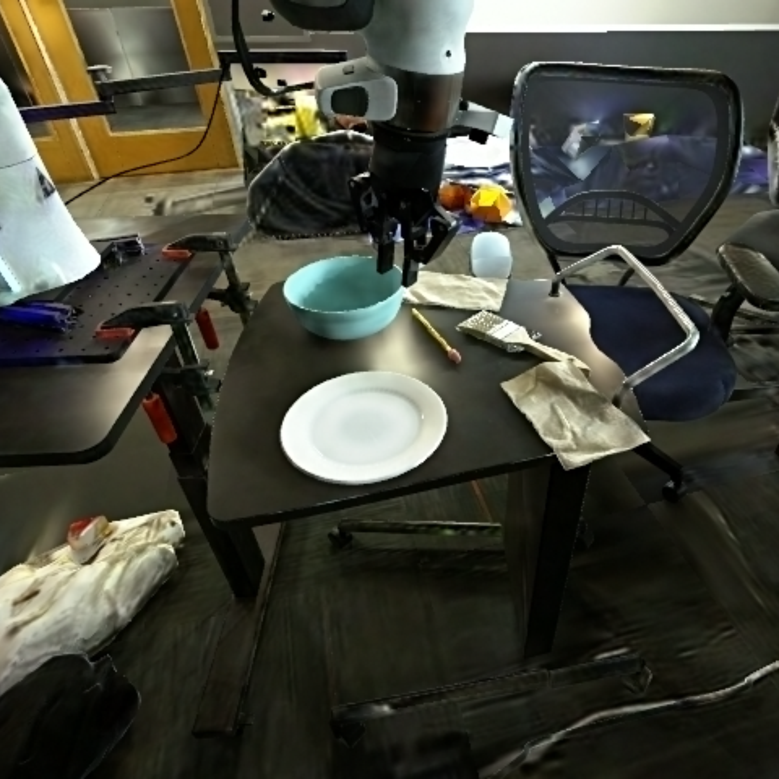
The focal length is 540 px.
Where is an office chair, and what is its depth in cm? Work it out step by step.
Location: (575, 129)
Opposite edges: (511, 167), (738, 167)
Apparent size = 738 - 511 = 227 px
Physical size ≈ 52.4 cm
Distance = focal length × physical size / apparent size = 540 × 52.4 / 227 = 124.7 cm
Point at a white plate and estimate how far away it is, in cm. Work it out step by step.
Location: (370, 434)
Opposite edges: (281, 427), (446, 427)
Apparent size = 446 - 281 = 165 px
Physical size ≈ 18.8 cm
Distance = focal length × physical size / apparent size = 540 × 18.8 / 165 = 61.5 cm
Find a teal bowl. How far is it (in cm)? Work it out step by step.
Location: (346, 281)
Opposite edges: (285, 297), (402, 297)
Apparent size = 402 - 285 = 117 px
Physical size ≈ 17.1 cm
Distance = focal length × physical size / apparent size = 540 × 17.1 / 117 = 78.9 cm
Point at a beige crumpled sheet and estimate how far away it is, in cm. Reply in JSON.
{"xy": [572, 426], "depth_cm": 62.6}
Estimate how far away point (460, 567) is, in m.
1.285
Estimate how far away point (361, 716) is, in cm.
94.9
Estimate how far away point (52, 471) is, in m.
1.528
